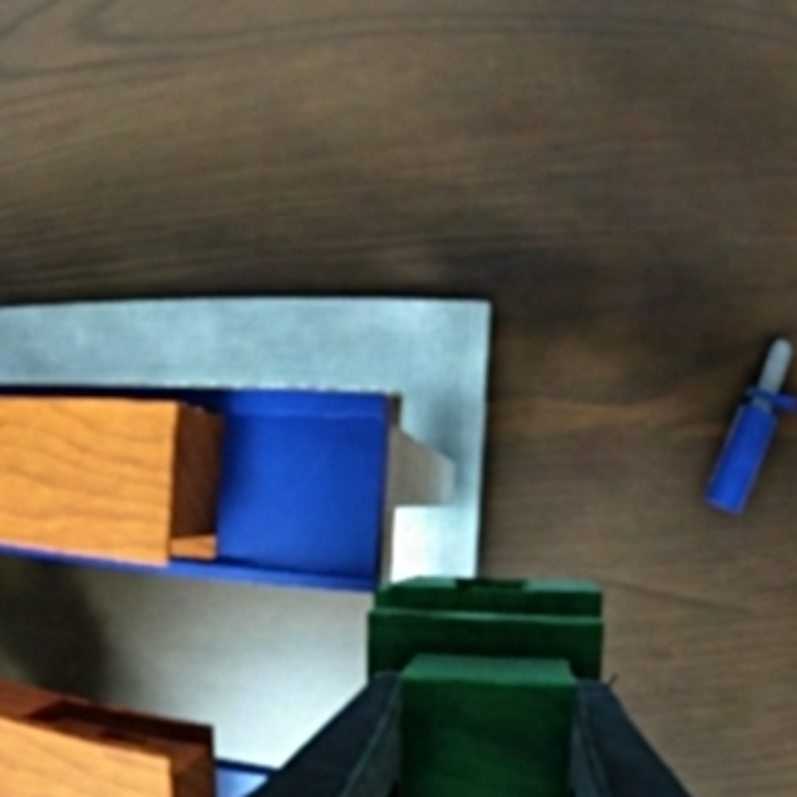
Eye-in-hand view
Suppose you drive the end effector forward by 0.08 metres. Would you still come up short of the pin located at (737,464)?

yes

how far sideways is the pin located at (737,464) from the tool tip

0.086 metres to the right

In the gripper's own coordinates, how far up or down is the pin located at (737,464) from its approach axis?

0.039 metres down

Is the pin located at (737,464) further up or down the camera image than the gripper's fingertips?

up

